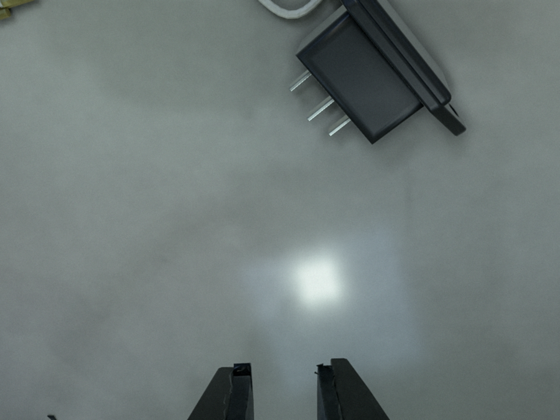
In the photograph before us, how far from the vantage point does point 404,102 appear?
0.425 feet

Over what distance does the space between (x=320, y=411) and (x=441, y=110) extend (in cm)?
6.9

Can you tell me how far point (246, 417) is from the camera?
0.082 meters

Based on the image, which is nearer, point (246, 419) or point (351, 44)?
point (246, 419)

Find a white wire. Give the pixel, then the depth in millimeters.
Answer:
(313, 5), 138 millimeters

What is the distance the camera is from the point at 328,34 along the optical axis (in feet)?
0.412

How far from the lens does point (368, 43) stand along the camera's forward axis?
0.410 ft

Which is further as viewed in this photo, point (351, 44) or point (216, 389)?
point (351, 44)

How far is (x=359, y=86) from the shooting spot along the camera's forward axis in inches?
5.09

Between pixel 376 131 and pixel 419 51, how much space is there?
0.061ft

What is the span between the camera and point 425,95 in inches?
4.97

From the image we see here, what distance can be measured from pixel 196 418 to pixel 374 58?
0.262ft

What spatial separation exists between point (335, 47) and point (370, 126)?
1.9 cm

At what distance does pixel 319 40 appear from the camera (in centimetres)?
12.7

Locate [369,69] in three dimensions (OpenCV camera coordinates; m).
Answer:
(0.019, -0.029, 0.127)

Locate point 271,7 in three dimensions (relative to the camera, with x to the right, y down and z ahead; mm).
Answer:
(-2, -45, 139)

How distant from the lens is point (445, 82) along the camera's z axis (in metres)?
0.132
